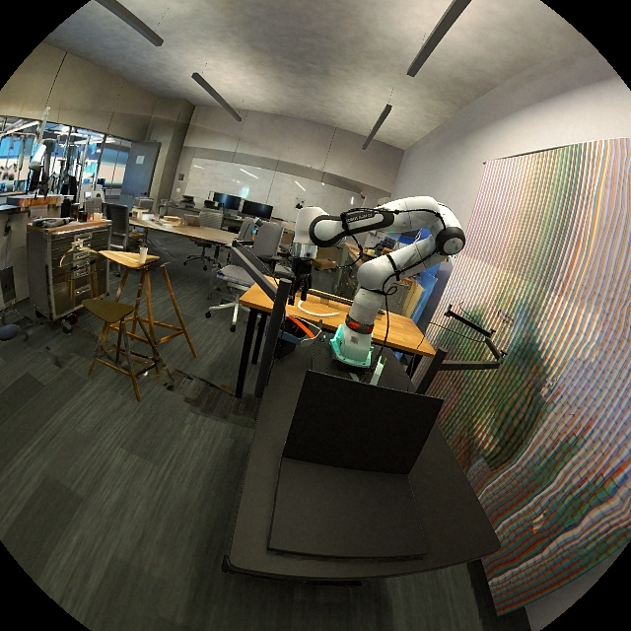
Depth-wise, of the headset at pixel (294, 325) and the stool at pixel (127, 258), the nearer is the headset.
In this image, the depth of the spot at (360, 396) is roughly 0.55 metres.
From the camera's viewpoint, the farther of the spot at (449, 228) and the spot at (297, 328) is the spot at (297, 328).
